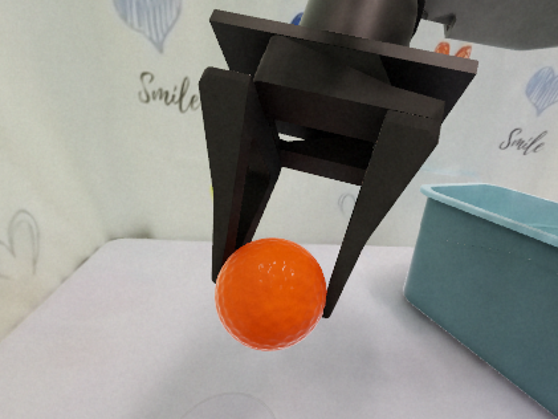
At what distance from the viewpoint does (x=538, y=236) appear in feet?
0.692

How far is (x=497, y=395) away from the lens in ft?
0.764

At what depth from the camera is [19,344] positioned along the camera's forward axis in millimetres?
290

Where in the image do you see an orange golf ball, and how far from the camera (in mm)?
(268, 292), 80 mm

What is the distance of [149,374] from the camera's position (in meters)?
0.258

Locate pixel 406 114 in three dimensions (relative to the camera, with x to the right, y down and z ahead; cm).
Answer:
(4.5, -3.1, 8.6)

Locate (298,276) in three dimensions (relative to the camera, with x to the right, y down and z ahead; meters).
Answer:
(0.008, 0.024, 0.084)

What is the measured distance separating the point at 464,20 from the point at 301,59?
0.132m

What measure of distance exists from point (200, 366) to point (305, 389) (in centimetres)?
11.3

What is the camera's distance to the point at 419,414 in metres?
0.217

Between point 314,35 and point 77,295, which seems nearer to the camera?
point 314,35

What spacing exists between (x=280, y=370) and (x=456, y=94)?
28.5cm

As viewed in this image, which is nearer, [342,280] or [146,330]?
[342,280]

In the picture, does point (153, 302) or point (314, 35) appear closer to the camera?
point (314, 35)

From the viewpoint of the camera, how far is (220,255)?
10.1cm

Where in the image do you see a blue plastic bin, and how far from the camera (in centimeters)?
(549, 283), 21.2 centimeters

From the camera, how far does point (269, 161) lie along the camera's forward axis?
135 mm

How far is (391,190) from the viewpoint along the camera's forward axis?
0.086 m

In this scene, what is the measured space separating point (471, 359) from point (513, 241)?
164 mm
